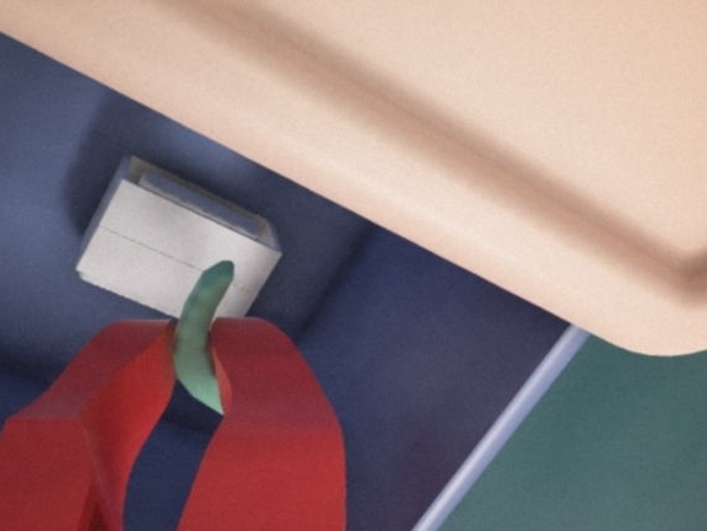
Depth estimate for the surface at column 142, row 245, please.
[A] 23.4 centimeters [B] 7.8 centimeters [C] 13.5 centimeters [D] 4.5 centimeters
C
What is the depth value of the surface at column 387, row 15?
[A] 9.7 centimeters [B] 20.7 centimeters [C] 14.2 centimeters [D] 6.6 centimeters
D
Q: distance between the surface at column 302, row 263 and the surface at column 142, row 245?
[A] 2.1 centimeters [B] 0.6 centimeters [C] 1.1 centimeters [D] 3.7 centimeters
D
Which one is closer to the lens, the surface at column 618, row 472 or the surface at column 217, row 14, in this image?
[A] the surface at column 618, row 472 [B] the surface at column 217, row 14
B
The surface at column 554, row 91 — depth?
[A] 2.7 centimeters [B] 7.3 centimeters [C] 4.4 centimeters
B
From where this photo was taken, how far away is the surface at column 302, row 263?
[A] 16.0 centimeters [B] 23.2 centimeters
A
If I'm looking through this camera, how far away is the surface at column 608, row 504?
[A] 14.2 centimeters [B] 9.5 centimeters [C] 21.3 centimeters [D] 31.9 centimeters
D
